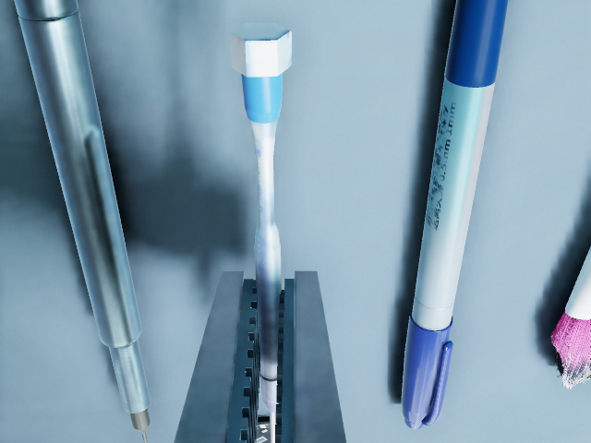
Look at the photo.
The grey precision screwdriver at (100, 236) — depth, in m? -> ~0.143 metres
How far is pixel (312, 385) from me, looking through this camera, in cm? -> ~10.6 centimetres
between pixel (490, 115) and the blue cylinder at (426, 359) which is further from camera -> the blue cylinder at (426, 359)
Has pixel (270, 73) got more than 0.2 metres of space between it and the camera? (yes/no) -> no
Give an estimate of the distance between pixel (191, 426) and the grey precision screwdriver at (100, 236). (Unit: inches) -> ~2.3 inches
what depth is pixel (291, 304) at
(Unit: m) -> ~0.123 metres
